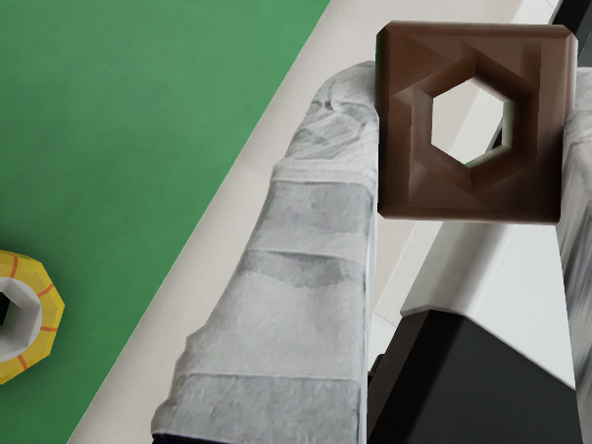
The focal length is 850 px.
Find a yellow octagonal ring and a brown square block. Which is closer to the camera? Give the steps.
Yellow octagonal ring: pixel (31, 317), depth ≈ 19.3 cm
Brown square block: pixel (539, 57), depth ≈ 10.8 cm
Compare the depths: 10.8 < 19.3
Answer: brown square block
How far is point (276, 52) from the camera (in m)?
0.245
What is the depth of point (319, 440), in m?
0.068
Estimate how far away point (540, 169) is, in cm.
10.9
